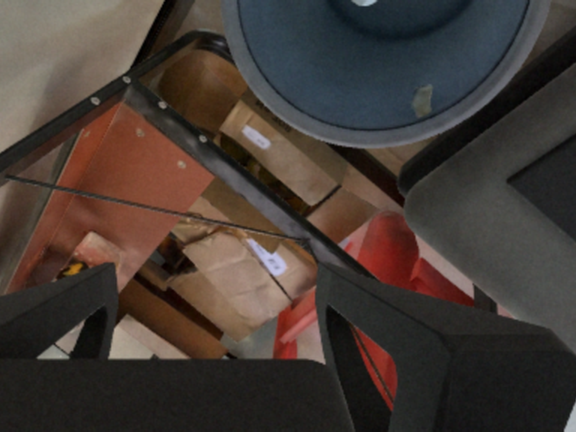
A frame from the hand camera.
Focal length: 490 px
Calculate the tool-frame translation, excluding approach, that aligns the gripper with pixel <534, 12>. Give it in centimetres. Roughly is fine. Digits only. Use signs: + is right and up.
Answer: (+24, +7)
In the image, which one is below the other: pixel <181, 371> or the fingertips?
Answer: pixel <181, 371>
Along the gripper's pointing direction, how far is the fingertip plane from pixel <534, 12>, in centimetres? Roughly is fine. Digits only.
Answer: 27
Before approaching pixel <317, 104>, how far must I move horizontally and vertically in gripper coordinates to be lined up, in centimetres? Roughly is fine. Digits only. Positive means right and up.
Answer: (+11, -3)
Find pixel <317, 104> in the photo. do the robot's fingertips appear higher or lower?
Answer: lower
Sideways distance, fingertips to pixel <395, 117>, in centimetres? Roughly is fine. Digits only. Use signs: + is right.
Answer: +18
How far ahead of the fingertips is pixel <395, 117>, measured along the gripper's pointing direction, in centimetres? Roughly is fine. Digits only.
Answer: 37
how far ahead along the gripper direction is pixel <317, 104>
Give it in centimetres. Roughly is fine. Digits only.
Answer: 40
